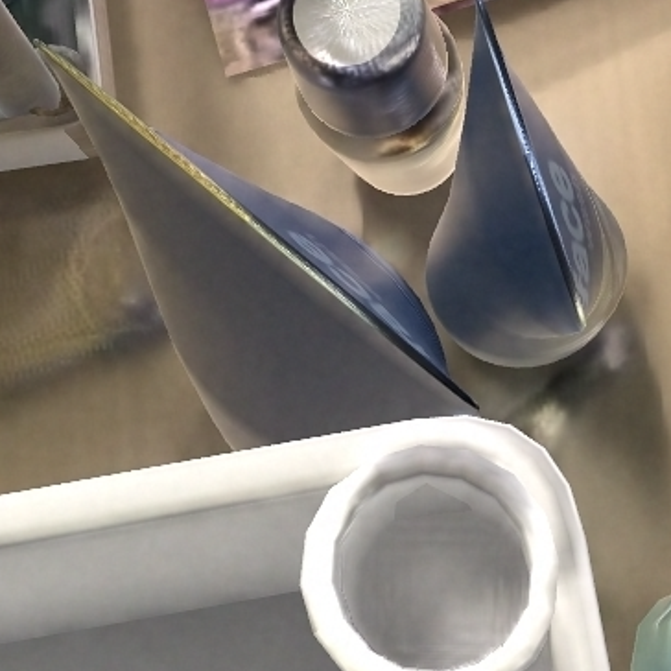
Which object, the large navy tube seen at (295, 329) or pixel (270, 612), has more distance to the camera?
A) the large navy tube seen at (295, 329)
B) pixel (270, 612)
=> A
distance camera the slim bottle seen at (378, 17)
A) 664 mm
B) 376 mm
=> B
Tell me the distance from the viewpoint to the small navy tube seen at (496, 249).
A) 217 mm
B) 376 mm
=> B
